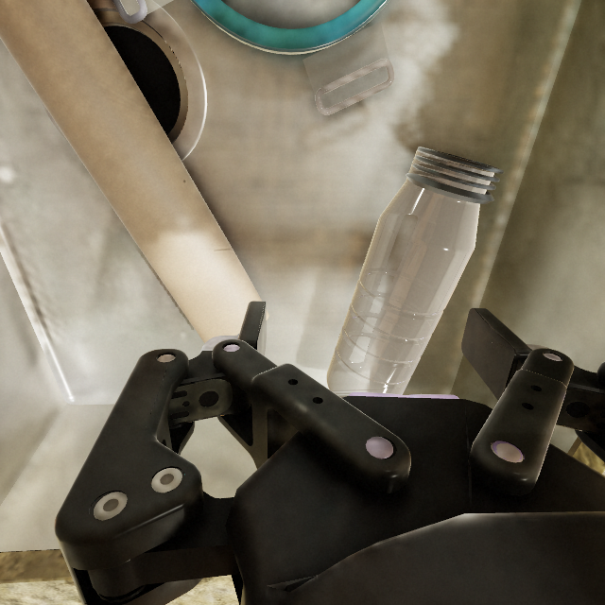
How far is the clear bottle near (x=392, y=276) to the beige tube near (x=150, y=191)? (Unit: centimetres) Reply in plain English.
Straight-line distance, the clear bottle near (x=392, y=276) to the beige tube near (x=150, y=191): 16.5 cm.
Could you work out the distance between the spot at pixel (x=585, y=279) and the spot at pixel (x=205, y=589)? (Unit: centimetres) Use a full sentence.
The distance from the spot at pixel (x=585, y=279) to the spot at pixel (x=205, y=589) is 31.5 cm.
I want to know how far the beige tube near (x=150, y=191) is from the camera. (Unit: centimetres) Use a full sentence.
The scene depth at the beige tube near (x=150, y=191) is 23.0 cm.
What distance separates the clear bottle near (x=392, y=276) from the camera? (Unit: centimetres) Use a full sentence.
In this image, the depth of the clear bottle near (x=392, y=276) is roughly 24.6 cm.
